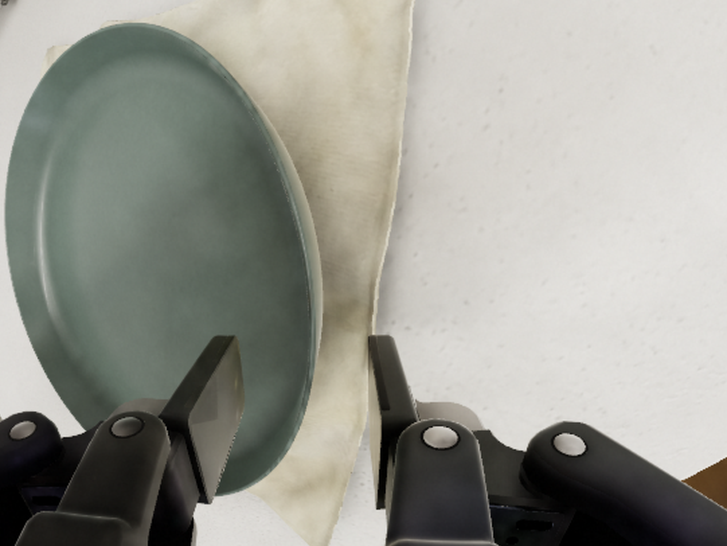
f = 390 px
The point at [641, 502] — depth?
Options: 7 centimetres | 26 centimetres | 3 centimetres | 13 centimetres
3 centimetres

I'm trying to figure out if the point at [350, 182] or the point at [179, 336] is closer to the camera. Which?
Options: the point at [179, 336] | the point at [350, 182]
the point at [350, 182]

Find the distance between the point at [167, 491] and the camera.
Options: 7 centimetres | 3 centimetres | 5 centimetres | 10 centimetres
5 centimetres

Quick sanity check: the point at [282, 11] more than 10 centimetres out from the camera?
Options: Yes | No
Yes

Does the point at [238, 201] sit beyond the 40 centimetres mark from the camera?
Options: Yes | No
No

